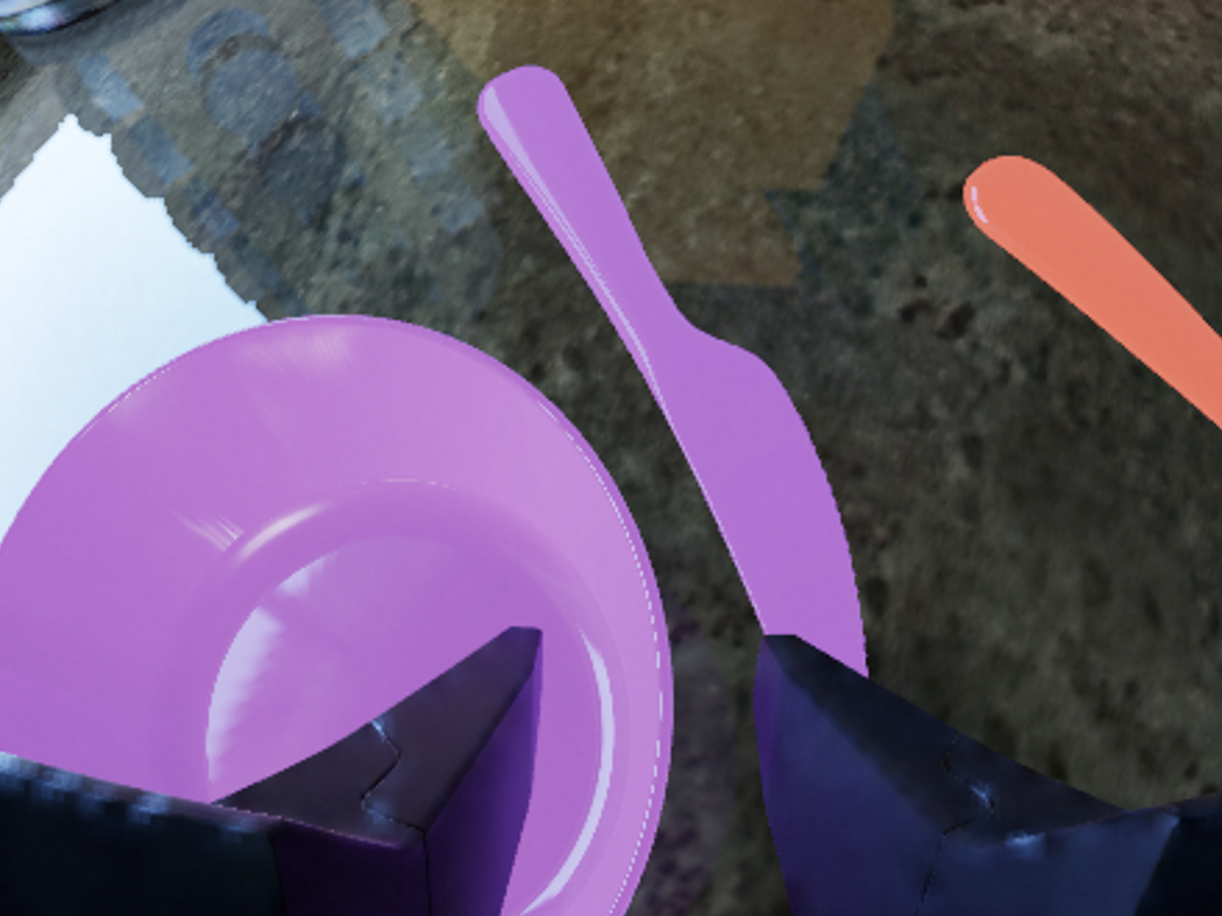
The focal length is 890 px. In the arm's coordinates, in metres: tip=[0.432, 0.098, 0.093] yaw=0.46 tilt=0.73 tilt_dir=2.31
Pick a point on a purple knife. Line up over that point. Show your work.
Purple knife: pixel (722, 430)
Going straight down, the gripper lands at: (657, 679)
Gap right in the image ~ 0.006 m
Gap up in the image ~ 0.050 m
Image right, in the arm's axes = (cos(yaw), sin(yaw)) = (cos(0.46), sin(0.46)) = (0.896, 0.444)
Image up, in the arm's axes = (-sin(yaw), cos(yaw)) = (-0.444, 0.896)
Move = gap right * image right + gap up * image up = 0.006 * (0.896, 0.444) + 0.050 * (-0.444, 0.896) = (-0.017, 0.047) m
Goal = tip + move = (0.432, 0.098) + (-0.017, 0.047) = (0.415, 0.145) m
Length of the move = sqrt((-0.017)**2 + 0.047**2) = 0.050 m
Lined up before moving (within 0.02 m)? 0.050 >= 0.02, so no
